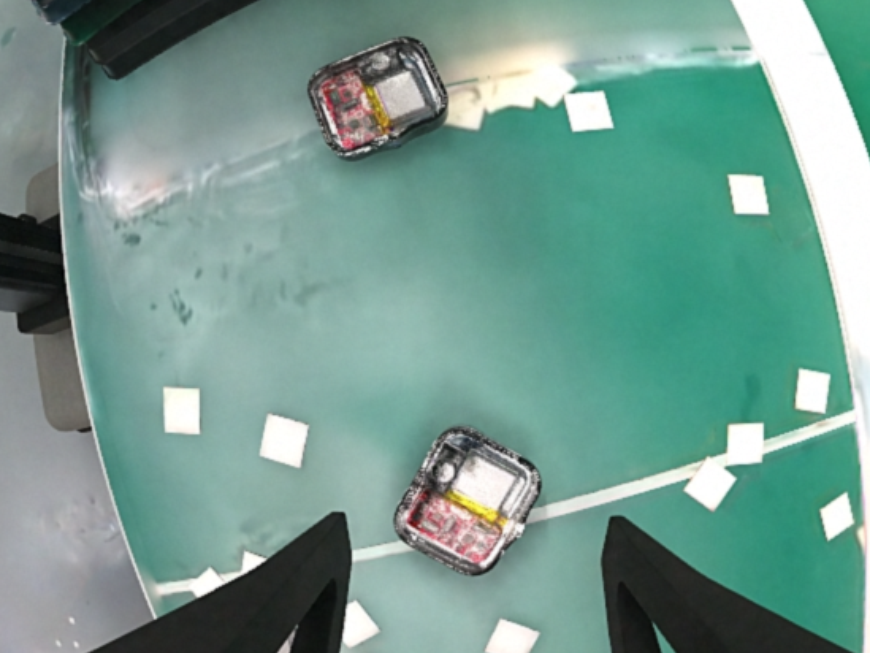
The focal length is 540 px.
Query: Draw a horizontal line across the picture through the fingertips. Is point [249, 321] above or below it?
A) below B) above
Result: B
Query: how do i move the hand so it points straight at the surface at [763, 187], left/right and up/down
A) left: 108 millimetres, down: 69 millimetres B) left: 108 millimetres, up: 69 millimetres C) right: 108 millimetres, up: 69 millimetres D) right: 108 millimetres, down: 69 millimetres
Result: C
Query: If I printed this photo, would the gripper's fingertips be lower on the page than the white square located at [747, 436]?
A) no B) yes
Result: B
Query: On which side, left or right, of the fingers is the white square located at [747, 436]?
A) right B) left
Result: A
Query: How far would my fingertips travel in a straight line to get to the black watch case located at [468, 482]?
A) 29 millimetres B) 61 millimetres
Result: B
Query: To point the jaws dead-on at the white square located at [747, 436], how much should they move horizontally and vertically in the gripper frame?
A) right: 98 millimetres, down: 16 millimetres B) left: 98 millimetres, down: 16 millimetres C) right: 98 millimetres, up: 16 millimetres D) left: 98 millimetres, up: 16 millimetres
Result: A
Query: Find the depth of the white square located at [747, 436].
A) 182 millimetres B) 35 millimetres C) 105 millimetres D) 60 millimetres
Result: A
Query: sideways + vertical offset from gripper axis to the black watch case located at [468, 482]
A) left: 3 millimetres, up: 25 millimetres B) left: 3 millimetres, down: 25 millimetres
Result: B
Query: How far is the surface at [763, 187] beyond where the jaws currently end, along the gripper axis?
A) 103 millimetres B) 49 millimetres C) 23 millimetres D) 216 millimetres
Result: A
